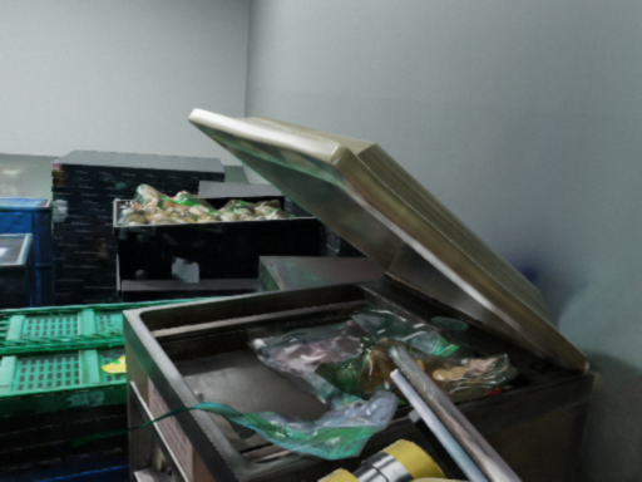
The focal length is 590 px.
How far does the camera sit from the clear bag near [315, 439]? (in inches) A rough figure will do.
25 inches
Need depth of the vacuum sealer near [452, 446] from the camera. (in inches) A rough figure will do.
15 inches
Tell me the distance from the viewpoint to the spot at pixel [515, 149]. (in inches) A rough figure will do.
44 inches
